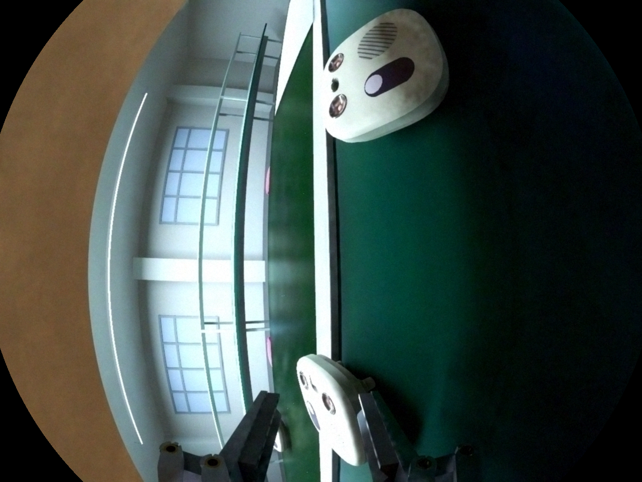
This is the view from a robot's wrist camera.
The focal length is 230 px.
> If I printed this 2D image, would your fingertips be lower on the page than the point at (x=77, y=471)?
no
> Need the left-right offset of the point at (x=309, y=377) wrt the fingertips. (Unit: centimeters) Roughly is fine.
1 centimetre to the left
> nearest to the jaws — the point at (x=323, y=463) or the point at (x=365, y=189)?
the point at (x=365, y=189)
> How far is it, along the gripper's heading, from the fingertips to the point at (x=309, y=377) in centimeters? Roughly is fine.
6 centimetres
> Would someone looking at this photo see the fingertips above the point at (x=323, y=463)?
yes
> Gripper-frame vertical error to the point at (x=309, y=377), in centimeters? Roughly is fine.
1 centimetre down
